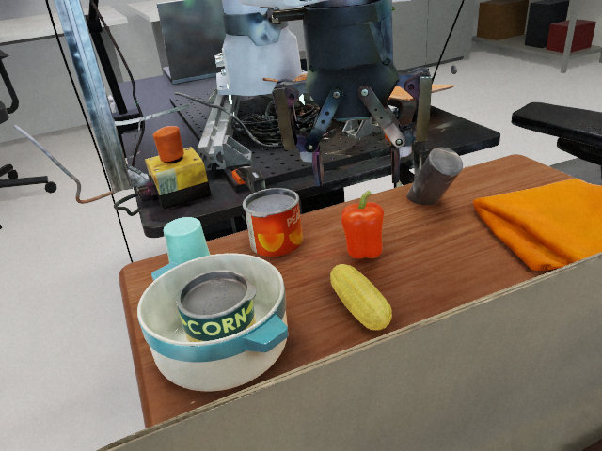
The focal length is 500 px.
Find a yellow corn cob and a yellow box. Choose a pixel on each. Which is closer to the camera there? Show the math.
Yellow corn cob: pixel (370, 310), depth ≈ 44.0 cm
Yellow box: pixel (178, 178), depth ≈ 70.7 cm
Depths: 44.0 < 70.7
Closer: yellow corn cob
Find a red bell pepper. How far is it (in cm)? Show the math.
Pixel: (362, 225)
Opposite edges: (362, 194), (362, 258)
Apparent size = 258 − 194 = 64 px
True size ≈ 7.0 cm
Distance = focal length × true size ÷ apparent size = 500 × 7.0 ÷ 64 = 54.7 cm
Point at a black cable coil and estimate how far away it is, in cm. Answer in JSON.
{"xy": [267, 123], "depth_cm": 85.0}
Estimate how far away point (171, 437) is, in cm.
19.3
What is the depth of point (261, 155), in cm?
82.9
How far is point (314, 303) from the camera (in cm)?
49.6
